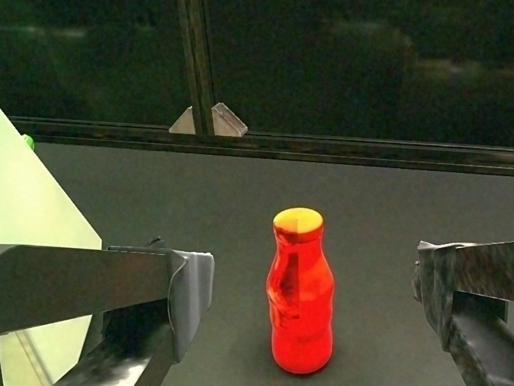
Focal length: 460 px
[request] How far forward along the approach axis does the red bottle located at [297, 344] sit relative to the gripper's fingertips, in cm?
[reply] 6.4 centimeters
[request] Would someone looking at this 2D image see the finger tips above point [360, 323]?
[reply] yes
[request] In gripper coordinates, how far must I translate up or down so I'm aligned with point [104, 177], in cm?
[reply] down: 2.8 centimeters
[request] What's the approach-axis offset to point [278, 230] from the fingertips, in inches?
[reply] 2.2 inches
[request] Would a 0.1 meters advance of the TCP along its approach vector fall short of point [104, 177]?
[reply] yes
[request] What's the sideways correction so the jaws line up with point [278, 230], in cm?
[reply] left: 1.6 centimeters
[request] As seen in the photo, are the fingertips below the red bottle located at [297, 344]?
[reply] no
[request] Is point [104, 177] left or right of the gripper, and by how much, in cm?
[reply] left: 19.1 centimeters
